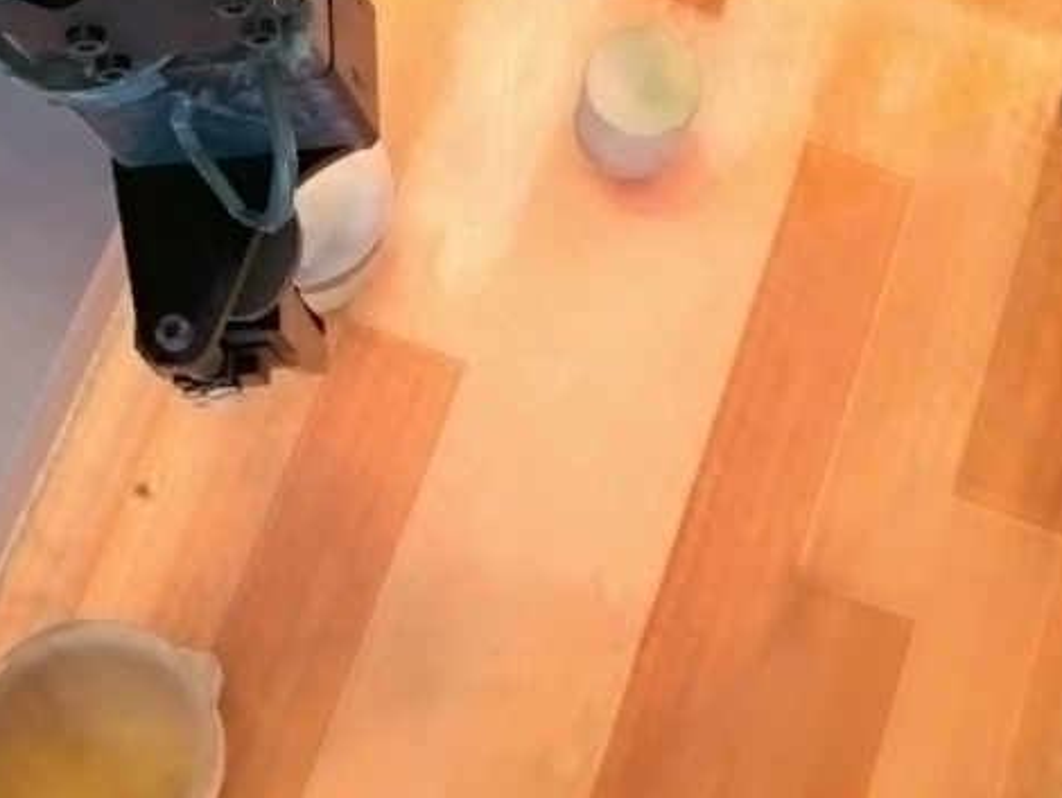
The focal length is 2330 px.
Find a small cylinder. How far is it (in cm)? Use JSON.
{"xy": [624, 93], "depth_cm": 55.1}
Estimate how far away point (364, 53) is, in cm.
40.3
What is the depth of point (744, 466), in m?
0.552
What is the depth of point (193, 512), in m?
0.527
